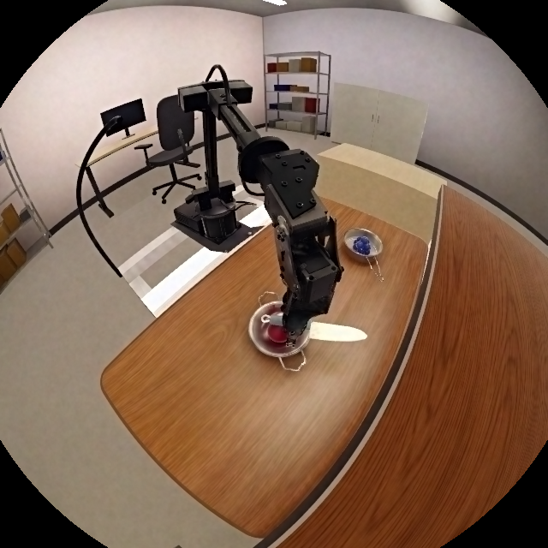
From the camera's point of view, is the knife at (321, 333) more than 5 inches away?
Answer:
yes
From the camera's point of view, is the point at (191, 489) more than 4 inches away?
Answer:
yes
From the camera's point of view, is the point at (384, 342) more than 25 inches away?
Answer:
no
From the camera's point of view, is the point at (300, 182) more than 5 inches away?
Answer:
yes
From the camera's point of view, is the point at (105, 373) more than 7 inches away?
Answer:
yes
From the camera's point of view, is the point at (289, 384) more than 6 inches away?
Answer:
yes
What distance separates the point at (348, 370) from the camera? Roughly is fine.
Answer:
roughly 12 inches
